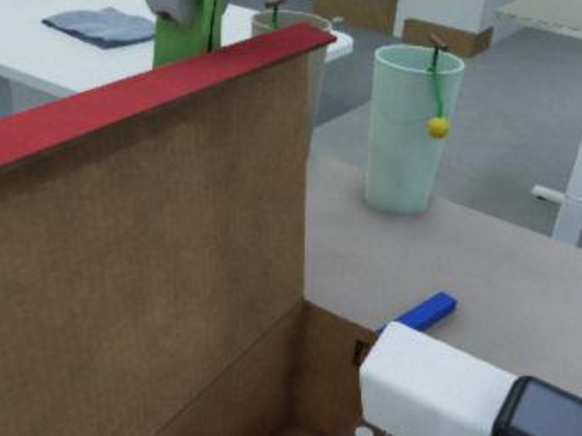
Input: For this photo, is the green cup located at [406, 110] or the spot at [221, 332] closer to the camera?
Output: The spot at [221, 332].
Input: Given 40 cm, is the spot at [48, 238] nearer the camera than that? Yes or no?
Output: Yes.
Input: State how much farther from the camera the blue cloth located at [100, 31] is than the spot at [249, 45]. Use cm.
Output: 91.3 cm.
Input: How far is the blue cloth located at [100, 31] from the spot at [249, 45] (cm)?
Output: 98.8 cm.
